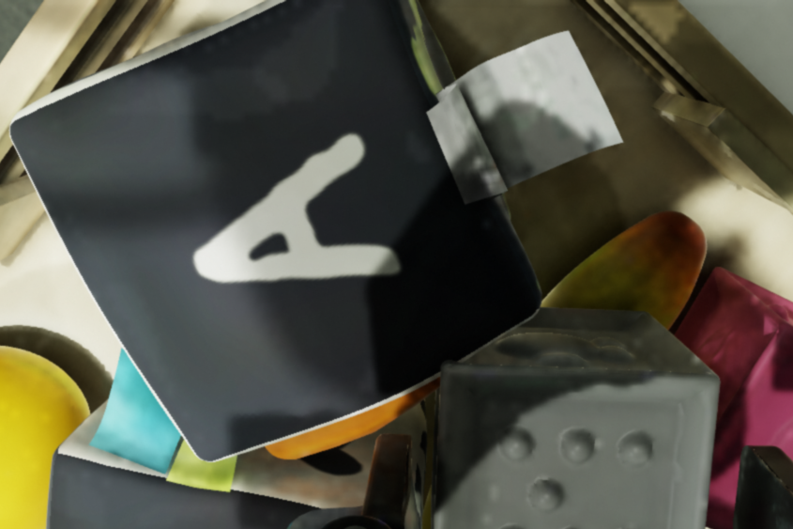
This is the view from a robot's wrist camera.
Depth-wise, along the approach, the yellow fruit at pixel (661, 287) lies in front of the fingers by 4 centimetres.
Depth-wise, along the approach, point (13, 86) lies in front of the fingers by 2 centimetres.
Depth-wise, along the approach, point (775, 258) lies in front of the fingers by 7 centimetres.
Depth-wise, along the approach, point (734, 384) lies in front of the fingers by 3 centimetres.
The lateral offset of the yellow fruit at pixel (661, 287) from the gripper fingertips is 3 centimetres right.
The left/right gap between the gripper fingers and point (775, 258) measures 7 centimetres right.
To line the gripper up with point (734, 384), it should move 5 centimetres right and 1 centimetre up.
Lining up the fingers on point (13, 86) means moving them 12 centimetres left and 8 centimetres up.
